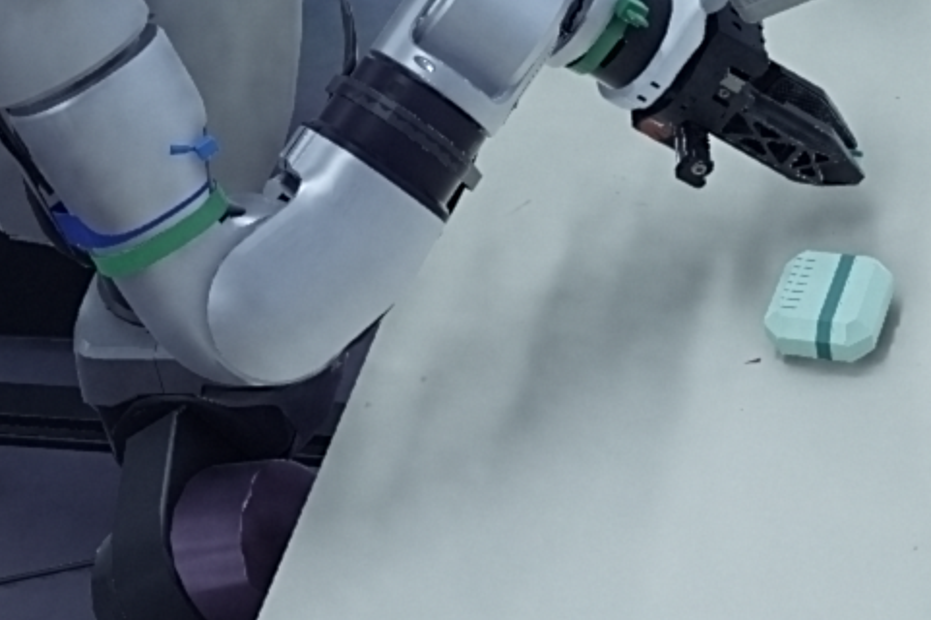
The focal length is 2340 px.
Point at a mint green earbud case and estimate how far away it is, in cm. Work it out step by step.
Position in the image: (827, 299)
Edge pixels: (772, 298), (886, 312)
Apparent size = √((886 − 772)² + (312 − 298)²) = 115 px
True size ≈ 4.7 cm
Distance = focal length × true size ÷ apparent size = 2340 × 4.7 ÷ 115 = 95.6 cm
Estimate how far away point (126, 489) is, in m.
1.12
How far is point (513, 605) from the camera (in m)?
0.89
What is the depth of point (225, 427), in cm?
113.5
